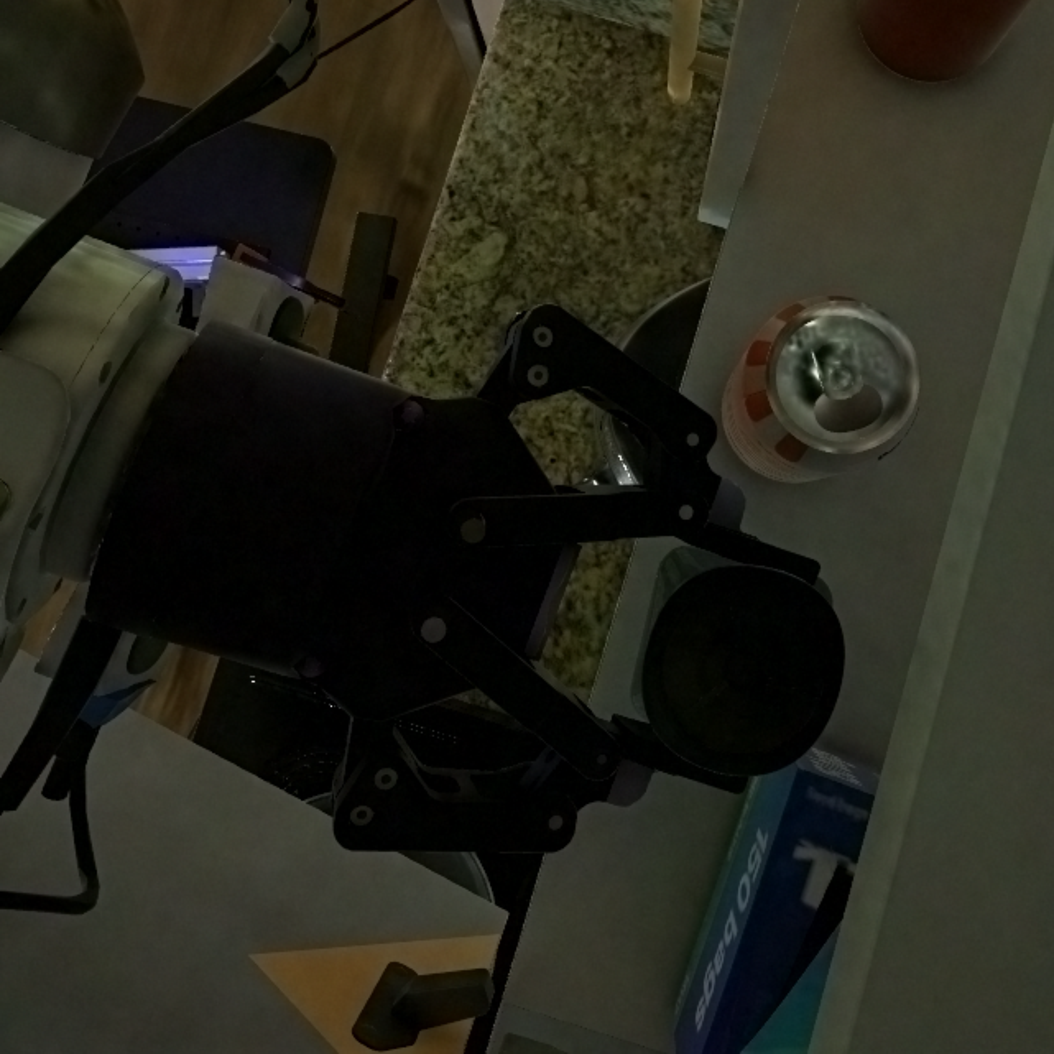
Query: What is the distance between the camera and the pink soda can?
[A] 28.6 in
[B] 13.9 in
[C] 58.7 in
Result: [B] 13.9 in
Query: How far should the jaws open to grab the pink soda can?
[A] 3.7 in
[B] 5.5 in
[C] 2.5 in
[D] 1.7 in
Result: [C] 2.5 in
